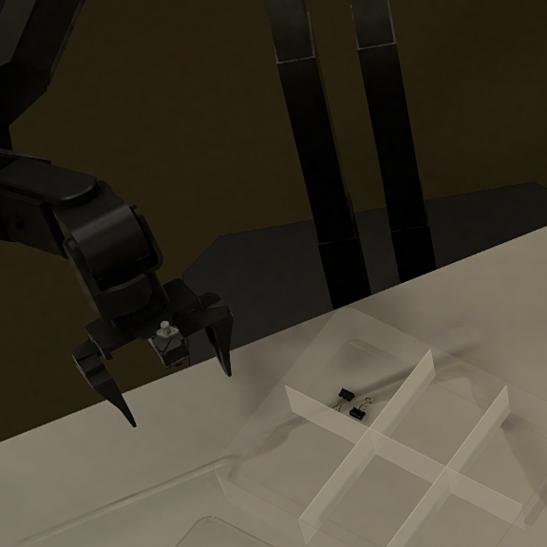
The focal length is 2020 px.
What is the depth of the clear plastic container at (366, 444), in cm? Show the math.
Actual span: about 32.0 cm
Edge pixels: (266, 396), (533, 523)
Span in the image = sqrt((533 - 266)^2 + (523 - 396)^2) = 296 px
Depth = focal length * actual span / span in the image = 2020 * 32.0 / 296 = 218.4 cm
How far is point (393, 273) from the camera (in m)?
2.984
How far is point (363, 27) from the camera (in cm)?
229.6
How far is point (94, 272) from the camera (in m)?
1.839
